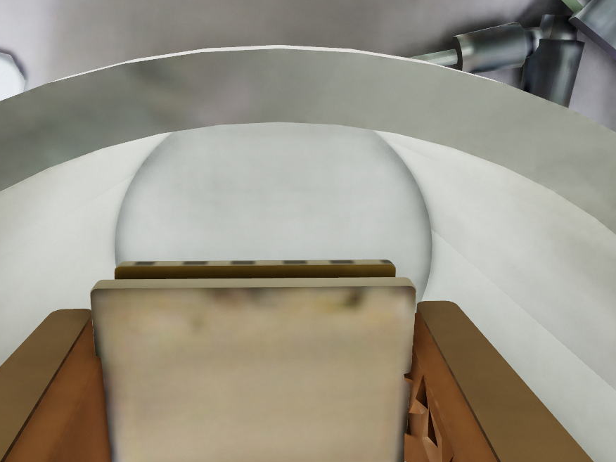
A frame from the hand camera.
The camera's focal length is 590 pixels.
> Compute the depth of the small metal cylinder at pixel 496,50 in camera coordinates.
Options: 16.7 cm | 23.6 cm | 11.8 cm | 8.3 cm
11.8 cm
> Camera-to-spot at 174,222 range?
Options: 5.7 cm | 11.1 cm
11.1 cm
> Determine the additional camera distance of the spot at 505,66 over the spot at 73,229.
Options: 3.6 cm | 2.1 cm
3.6 cm
